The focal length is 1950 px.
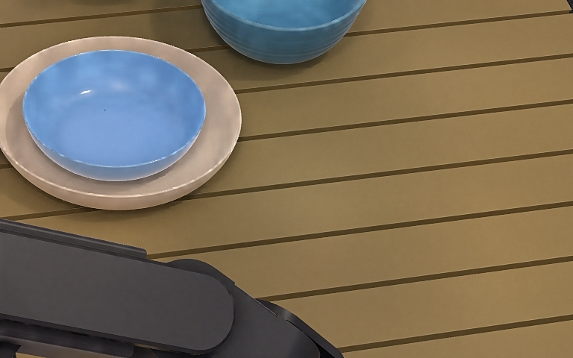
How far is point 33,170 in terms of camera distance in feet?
4.643

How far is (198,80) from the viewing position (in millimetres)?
1488

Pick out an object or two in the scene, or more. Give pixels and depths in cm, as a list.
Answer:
- blue dish (160, 101): 147.4 cm

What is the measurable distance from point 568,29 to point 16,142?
0.469 m

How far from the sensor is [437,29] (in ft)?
5.190

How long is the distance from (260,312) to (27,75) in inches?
19.97

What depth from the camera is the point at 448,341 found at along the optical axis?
4.339 feet

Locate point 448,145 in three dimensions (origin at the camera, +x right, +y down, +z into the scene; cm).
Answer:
(12.3, -2.5, 147.5)

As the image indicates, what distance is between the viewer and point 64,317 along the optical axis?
0.956 metres

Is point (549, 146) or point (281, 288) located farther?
point (549, 146)

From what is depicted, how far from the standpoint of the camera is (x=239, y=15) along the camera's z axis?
1563mm

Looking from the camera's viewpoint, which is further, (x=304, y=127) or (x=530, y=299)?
(x=304, y=127)

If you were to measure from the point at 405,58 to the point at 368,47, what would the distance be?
0.102ft

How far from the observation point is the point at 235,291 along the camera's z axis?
3.329ft

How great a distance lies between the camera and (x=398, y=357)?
1.308m

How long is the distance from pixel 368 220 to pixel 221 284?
419 mm

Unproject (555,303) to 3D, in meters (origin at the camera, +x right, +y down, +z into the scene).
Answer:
(0.187, 0.087, 1.357)

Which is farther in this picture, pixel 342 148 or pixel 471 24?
pixel 471 24
